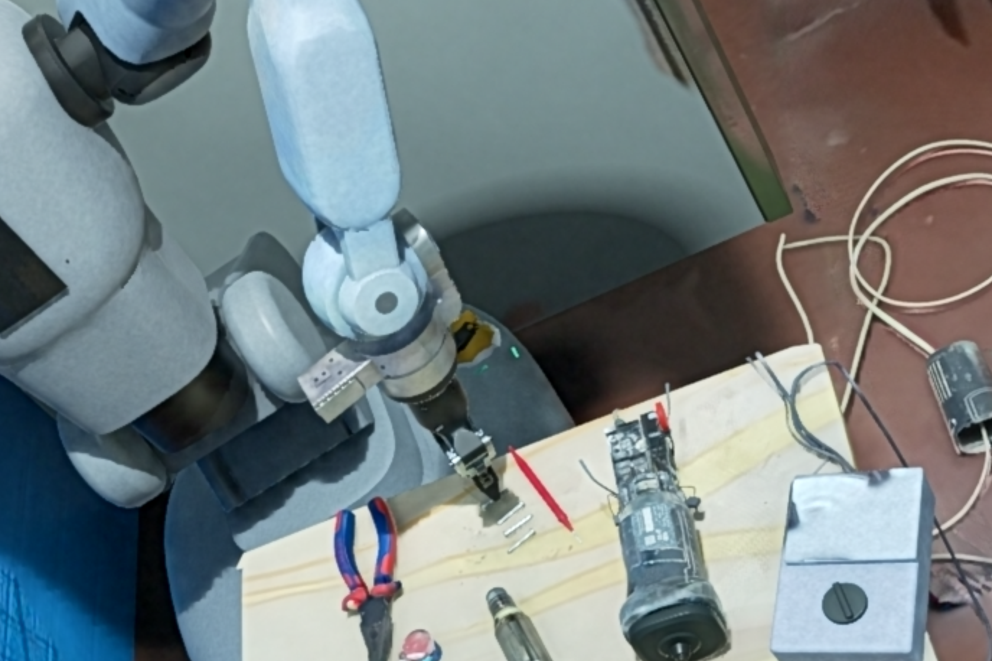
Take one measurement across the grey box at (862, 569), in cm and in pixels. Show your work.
Real span ≈ 10.9 cm
Edges: (780, 563), (929, 575)
Span in pixels = √((929 - 780)² + (575 - 563)²) = 149 px
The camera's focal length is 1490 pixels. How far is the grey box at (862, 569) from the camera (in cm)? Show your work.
Depth = focal length × real span / span in pixels = 1490 × 10.9 / 149 = 109.0 cm
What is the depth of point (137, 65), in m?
1.232
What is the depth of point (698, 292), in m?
2.077
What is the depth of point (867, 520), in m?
1.136
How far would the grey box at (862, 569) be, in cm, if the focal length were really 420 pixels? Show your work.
Depth = focal length × real span / span in pixels = 420 × 10.9 / 149 = 30.7 cm
